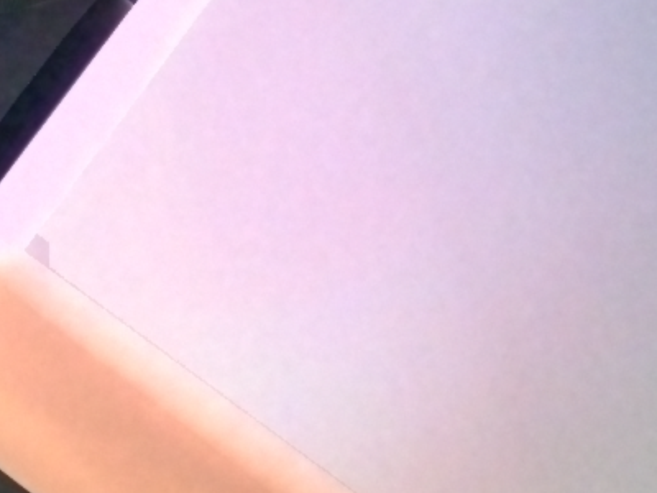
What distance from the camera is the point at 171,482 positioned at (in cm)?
17.8

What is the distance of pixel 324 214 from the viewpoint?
6.37 inches

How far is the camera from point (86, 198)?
0.159m

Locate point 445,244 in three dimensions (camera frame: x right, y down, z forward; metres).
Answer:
(0.007, 0.000, 0.163)

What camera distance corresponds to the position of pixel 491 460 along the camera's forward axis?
16.1 centimetres

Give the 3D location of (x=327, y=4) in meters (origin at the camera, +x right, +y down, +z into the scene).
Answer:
(0.000, -0.015, 0.165)

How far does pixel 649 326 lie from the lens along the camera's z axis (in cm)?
16.5

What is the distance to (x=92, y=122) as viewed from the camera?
0.160 m

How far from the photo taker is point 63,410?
0.591ft

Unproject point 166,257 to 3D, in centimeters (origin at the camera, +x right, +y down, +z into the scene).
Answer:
(-1.0, 0.1, 15.9)

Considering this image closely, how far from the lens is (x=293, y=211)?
0.161 m

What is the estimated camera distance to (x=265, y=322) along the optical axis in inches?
6.28
